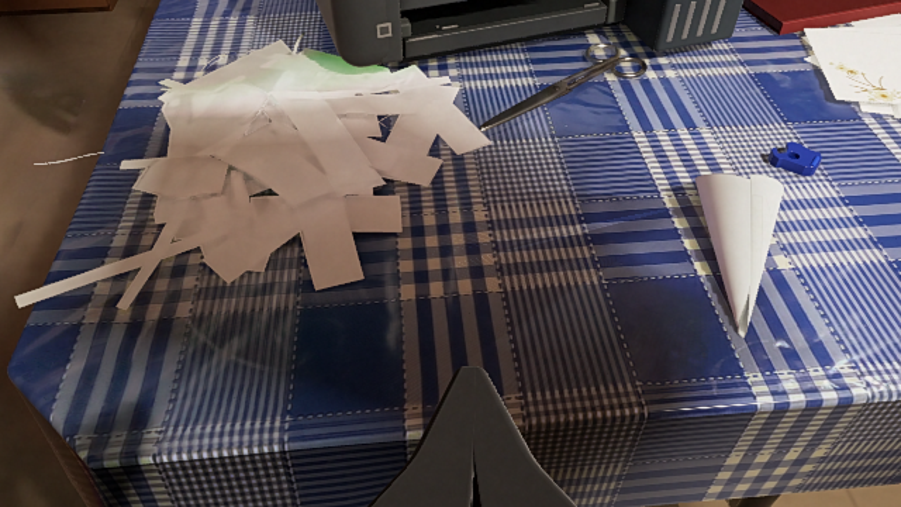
how far forward along the approach axis is the small paper offcut located at (x=204, y=175) relative to the finger tips
13.7 in
how far forward along the approach axis is the large paper offcut located at (x=320, y=126) relative to the finger tips
15.6 in
how far forward along the approach axis is the spot at (x=870, y=416) relative to the finger tips
7.7 in
how far forward along the approach axis is the spot at (x=858, y=452) relative to the finger tips
8.2 in
how far forward along the approach axis is the spot at (x=202, y=249) relative to the finger tips
11.2 in
If you want to line up with the small paper offcut located at (x=204, y=175), is it a left or a right move?
left
left or right of the jaws: the large paper offcut located at (x=320, y=126)
left
left or right of the gripper, the spot at (x=858, y=452)?
right
